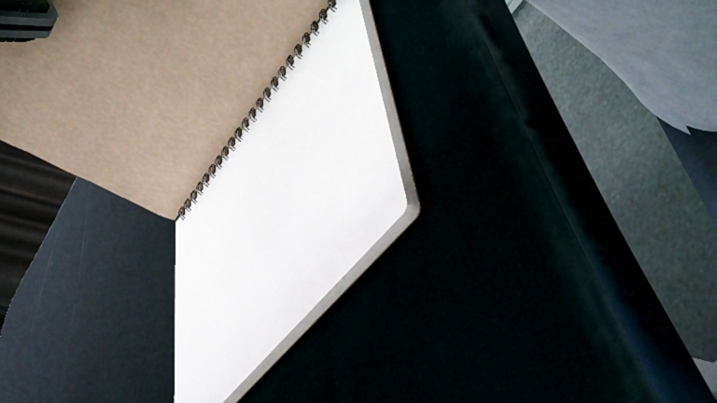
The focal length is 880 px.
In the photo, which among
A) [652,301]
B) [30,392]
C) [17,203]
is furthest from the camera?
[17,203]

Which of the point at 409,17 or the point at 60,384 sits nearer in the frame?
the point at 409,17

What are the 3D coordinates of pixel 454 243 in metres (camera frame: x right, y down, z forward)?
(0.035, 0.015, 0.325)

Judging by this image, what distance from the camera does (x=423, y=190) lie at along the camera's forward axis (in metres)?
0.351

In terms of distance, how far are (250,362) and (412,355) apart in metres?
0.119

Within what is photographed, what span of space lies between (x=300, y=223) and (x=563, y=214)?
6.41 inches

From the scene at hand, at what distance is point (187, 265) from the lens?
52.8cm

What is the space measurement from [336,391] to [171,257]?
24.5 cm

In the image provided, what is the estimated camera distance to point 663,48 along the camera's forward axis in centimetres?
19.9

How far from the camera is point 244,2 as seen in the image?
457mm

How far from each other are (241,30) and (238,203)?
0.094m

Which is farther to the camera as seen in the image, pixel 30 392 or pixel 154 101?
pixel 30 392

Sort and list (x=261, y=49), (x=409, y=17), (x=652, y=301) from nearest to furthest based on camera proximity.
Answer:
(x=652, y=301), (x=409, y=17), (x=261, y=49)

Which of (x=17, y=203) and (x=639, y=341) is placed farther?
(x=17, y=203)

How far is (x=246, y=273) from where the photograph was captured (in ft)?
1.487

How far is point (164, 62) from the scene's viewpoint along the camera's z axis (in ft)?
1.595

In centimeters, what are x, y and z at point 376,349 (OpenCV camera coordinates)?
(0.7, 5.8, 34.9)

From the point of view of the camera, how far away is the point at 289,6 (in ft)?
1.494

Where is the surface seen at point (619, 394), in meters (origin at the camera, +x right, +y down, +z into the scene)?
(0.072, 0.053, 0.243)

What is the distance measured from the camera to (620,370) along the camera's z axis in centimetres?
24.5

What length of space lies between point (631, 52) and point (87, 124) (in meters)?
0.382

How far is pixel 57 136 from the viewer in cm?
52.9

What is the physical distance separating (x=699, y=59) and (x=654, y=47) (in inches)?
0.40
